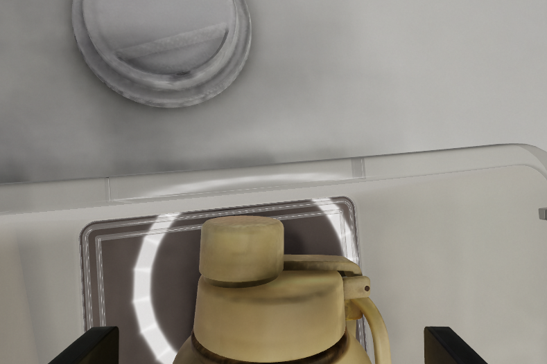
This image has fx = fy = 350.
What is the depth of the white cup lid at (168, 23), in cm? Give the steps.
True size ≈ 9.2 cm
Endpoints: (72, 23), (251, 23)
Size in the image = 251 − 72 = 179 px
Depth = focal length × true size ÷ size in the image = 350 × 9.2 ÷ 179 = 18.0 cm
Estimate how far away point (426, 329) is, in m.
0.096
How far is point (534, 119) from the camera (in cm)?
24.7
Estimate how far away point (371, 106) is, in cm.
21.9
